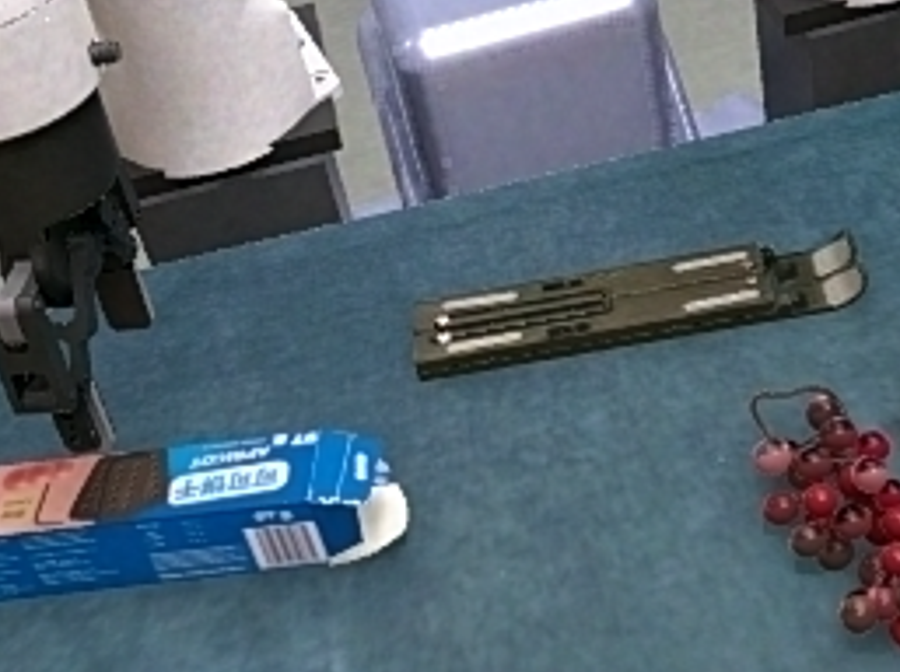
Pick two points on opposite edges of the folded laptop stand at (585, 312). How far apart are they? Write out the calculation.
Physical size ≈ 26.1 cm
Endpoints: (413, 342), (864, 265)
Apparent size = sqrt((864 - 413)^2 + (342 - 265)^2) = 458 px
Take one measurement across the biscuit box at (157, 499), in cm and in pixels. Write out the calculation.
Physical size ≈ 6.7 cm
Endpoints: (152, 448), (167, 580)
Apparent size = sqrt((167 - 152)^2 + (580 - 448)^2) = 133 px
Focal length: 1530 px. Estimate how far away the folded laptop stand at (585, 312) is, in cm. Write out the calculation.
Depth = focal length * physical size / apparent size = 1530 * 26.1 / 458 = 87.2 cm
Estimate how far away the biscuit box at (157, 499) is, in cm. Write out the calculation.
Depth = focal length * physical size / apparent size = 1530 * 6.7 / 133 = 77.1 cm
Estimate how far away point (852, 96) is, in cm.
114.6
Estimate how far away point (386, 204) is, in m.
1.657
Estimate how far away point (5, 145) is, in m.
0.603
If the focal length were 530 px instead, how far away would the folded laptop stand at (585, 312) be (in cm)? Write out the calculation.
Depth = focal length * physical size / apparent size = 530 * 26.1 / 458 = 30.2 cm
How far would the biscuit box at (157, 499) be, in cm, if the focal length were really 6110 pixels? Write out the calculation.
Depth = focal length * physical size / apparent size = 6110 * 6.7 / 133 = 307.8 cm
